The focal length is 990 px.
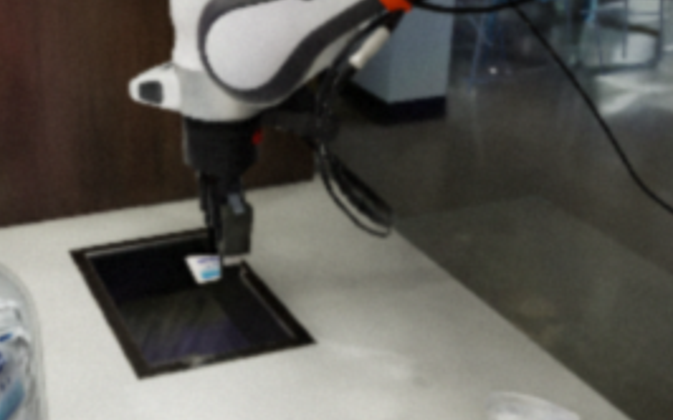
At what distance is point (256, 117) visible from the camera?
0.932m

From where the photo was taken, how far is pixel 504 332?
3.431 ft

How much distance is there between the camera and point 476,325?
1056 mm

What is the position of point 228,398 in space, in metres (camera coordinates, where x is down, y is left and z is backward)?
(0.174, 0.100, -0.909)

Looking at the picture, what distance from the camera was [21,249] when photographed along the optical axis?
1150 mm

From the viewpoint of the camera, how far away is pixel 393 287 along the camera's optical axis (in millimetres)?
1118

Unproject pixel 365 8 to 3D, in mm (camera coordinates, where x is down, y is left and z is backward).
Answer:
(-145, -19, -728)

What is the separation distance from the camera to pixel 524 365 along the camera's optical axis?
99.4cm

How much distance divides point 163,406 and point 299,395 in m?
0.127

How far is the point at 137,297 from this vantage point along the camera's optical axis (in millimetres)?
1203

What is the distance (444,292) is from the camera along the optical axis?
111.4 cm

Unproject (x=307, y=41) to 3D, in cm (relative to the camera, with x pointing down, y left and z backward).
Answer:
(-12.6, 2.3, -74.6)

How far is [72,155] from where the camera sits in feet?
3.935
